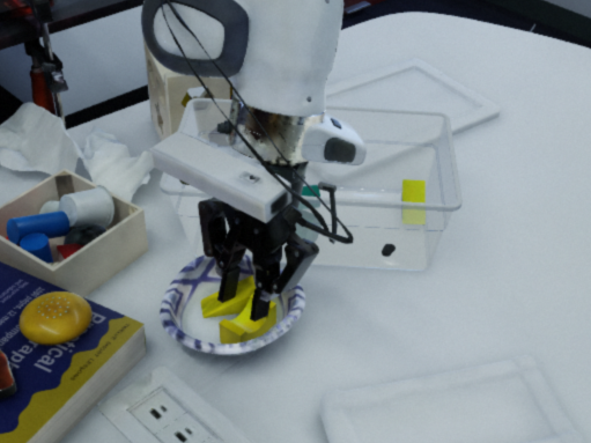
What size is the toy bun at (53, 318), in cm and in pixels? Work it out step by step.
True size ~ 6.7 cm
Endpoints: (19, 318), (91, 318)
Size in the image = 91 - 19 = 72 px
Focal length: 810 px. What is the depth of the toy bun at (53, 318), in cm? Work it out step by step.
Depth = focal length * true size / size in the image = 810 * 6.7 / 72 = 75.4 cm
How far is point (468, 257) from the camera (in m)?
0.985
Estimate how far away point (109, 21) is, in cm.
236.0
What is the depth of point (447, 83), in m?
1.303
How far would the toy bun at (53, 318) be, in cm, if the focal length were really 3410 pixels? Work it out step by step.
Depth = focal length * true size / size in the image = 3410 * 6.7 / 72 = 317.3 cm
